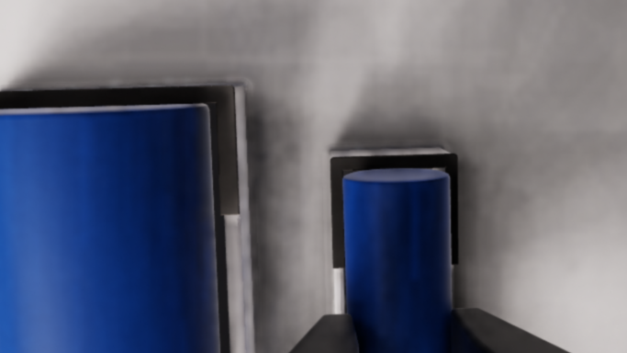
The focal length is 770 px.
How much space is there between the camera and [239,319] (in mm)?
111

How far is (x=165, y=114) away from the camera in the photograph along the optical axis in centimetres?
9.7

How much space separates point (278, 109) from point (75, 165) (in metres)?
0.040

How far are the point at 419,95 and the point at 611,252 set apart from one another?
4.2cm

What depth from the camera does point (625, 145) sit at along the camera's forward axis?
0.411 ft

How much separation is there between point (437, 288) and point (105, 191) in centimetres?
4.4

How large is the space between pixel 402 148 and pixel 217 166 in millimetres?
30

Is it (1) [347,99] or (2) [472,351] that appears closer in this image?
(2) [472,351]

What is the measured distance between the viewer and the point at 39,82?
123 millimetres

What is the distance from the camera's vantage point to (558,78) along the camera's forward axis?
0.124 meters

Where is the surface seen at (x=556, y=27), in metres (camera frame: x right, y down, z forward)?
(0.039, -0.024, 0.123)

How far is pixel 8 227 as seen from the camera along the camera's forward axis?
3.69 inches

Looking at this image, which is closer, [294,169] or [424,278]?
[424,278]

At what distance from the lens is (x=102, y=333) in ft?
0.311

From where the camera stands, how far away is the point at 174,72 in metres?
0.123

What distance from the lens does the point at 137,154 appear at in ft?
0.309

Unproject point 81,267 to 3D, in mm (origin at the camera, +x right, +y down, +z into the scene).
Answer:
(-28, 11, 93)

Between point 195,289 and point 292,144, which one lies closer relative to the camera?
point 195,289

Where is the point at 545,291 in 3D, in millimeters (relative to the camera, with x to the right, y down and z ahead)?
(39, 19, 128)

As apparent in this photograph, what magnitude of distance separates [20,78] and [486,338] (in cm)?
8.2

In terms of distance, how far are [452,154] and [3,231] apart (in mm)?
62
